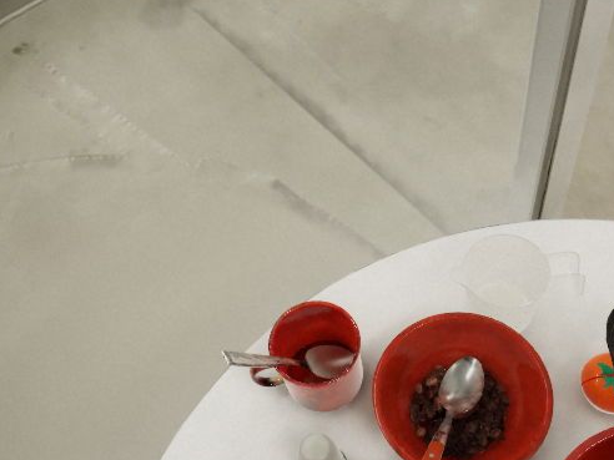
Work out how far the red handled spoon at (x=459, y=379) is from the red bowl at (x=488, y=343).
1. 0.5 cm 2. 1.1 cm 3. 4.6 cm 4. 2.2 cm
3.
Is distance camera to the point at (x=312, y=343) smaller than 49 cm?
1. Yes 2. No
2.
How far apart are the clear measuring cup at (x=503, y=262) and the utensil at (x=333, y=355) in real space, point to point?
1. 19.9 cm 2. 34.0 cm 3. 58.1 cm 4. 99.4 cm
1.
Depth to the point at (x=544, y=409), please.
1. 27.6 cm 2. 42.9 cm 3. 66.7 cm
3.
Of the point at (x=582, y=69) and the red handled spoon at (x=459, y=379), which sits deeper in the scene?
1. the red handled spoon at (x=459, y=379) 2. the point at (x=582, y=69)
2.
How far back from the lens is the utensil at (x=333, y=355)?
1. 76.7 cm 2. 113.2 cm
1.
